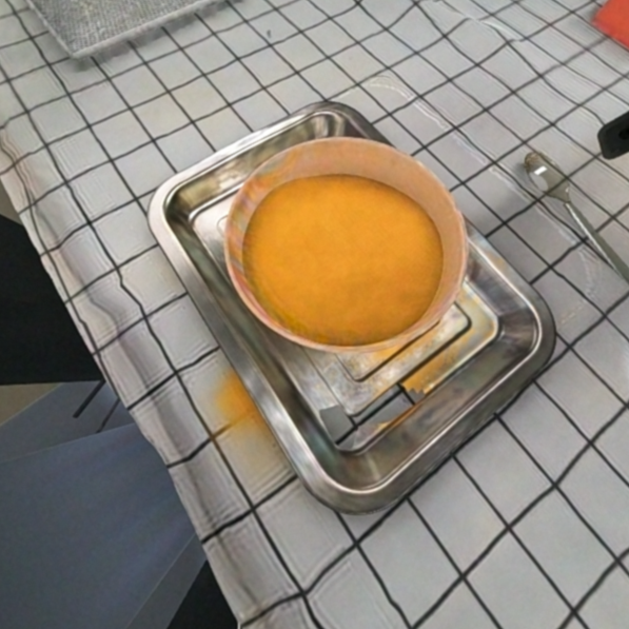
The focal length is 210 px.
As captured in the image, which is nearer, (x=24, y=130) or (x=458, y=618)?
(x=458, y=618)

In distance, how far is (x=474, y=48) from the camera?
0.221 metres

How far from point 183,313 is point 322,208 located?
0.387ft

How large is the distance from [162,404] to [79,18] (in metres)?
0.390

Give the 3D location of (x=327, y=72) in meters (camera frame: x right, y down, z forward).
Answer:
(0.014, -0.237, 0.217)

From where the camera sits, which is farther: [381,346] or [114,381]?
[114,381]

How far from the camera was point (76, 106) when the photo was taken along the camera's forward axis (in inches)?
8.07

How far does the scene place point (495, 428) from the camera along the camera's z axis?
0.131m

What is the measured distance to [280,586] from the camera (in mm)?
113

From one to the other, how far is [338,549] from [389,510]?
0.035m

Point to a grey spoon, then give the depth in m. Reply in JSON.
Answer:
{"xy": [546, 172], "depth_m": 0.181}

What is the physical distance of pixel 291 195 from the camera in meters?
0.127

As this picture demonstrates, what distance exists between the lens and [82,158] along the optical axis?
0.189 m

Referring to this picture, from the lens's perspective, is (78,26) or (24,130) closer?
(24,130)

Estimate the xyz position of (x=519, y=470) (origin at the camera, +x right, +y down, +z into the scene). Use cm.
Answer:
(12.5, 9.5, 12.5)

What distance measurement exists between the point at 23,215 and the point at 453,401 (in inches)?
13.44

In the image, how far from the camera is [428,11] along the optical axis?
229 millimetres

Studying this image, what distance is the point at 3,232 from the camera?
0.247 metres
